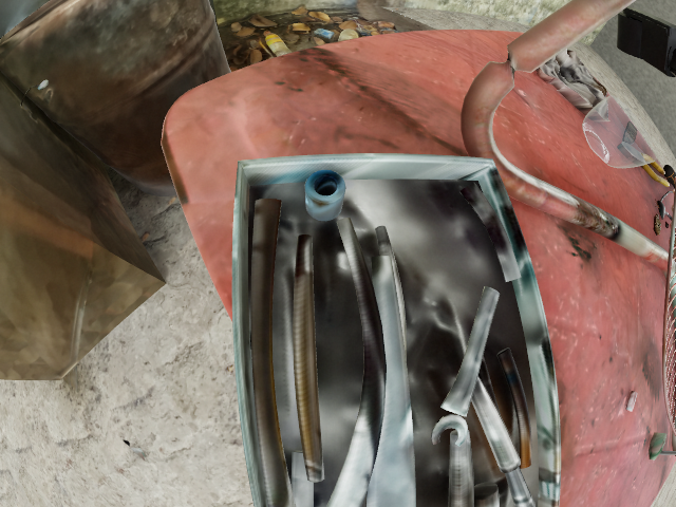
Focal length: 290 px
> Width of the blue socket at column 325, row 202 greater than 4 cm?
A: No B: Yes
A
